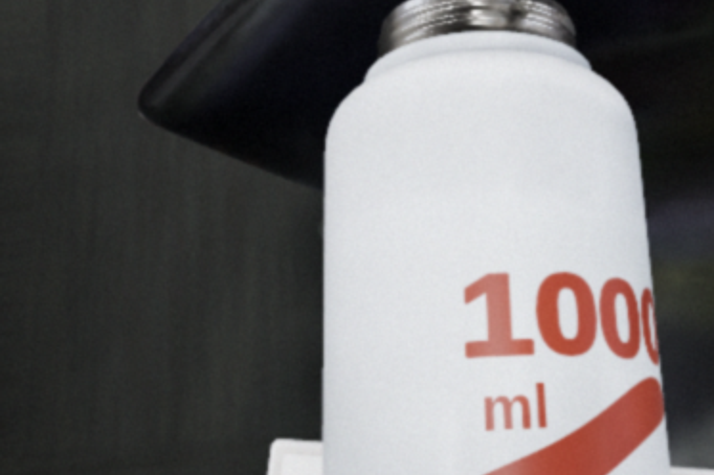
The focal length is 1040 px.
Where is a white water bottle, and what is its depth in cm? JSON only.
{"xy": [448, 353], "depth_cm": 24.0}
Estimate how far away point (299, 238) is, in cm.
108.1
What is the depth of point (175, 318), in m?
1.055
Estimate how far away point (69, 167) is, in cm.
111.0
